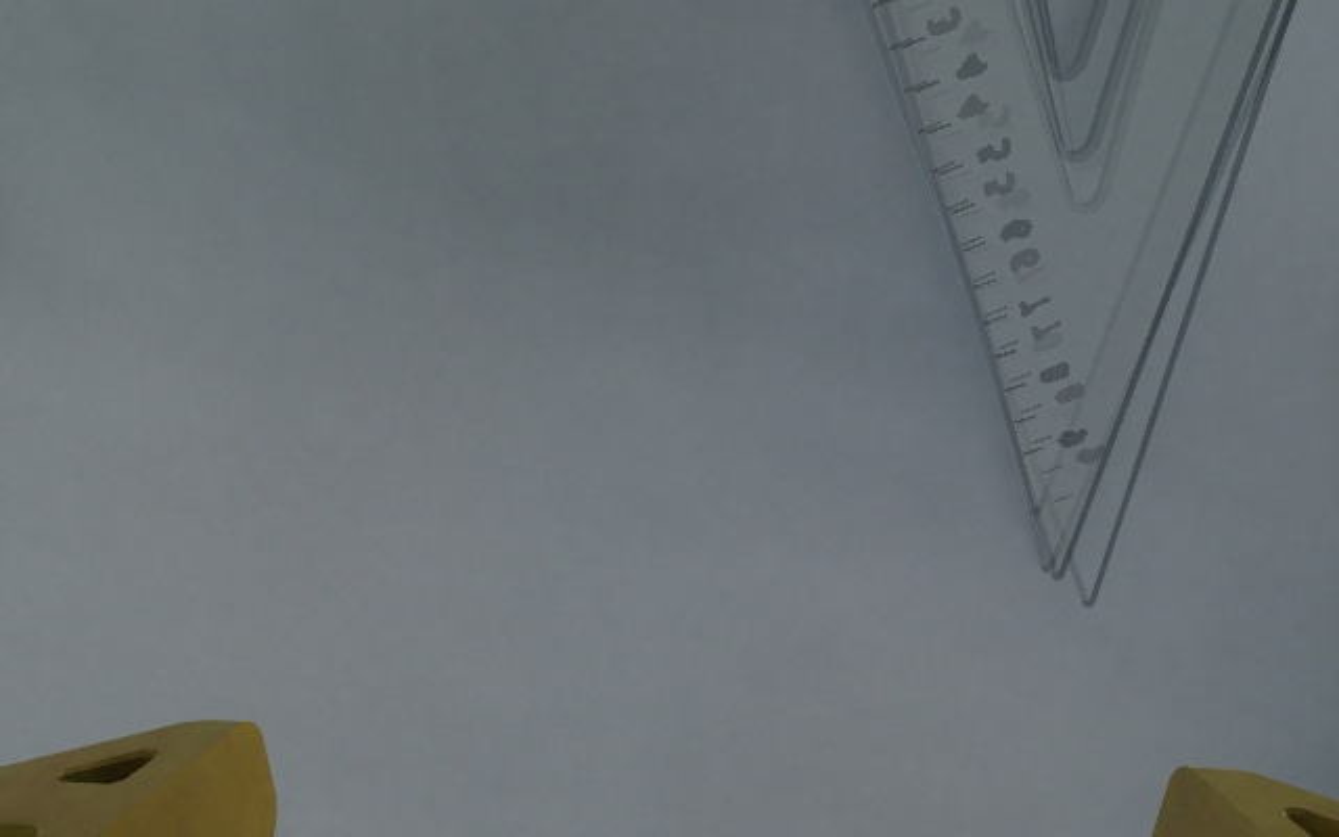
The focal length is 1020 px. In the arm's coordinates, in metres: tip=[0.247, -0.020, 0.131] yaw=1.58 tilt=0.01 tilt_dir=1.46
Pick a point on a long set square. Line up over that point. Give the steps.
Long set square: at (1051, 323)
Spot straight below the gripper: (707, 460)
Gap right in the image ≈ 0.041 m
Gap up in the image ≈ 0.026 m
Image right, in the arm's axes = (cos(yaw), sin(yaw)) = (cos(1.58), sin(1.58)) = (-0.009, 1.000)
Image up, in the arm's axes = (-sin(yaw), cos(yaw)) = (-1.000, -0.009)
Move = gap right × image right + gap up × image up = 0.041 × (-0.009, 1.000) + 0.026 × (-1.000, -0.009) = (-0.026, 0.041) m
New position = tip + move = (0.247, -0.020) + (-0.026, 0.041) = (0.221, 0.021) m
Distance to move = √((-0.026)² + 0.041²) = 0.049 m
Lined up to begin with (within 0.02 m)? 0.049 ≥ 0.02, so no
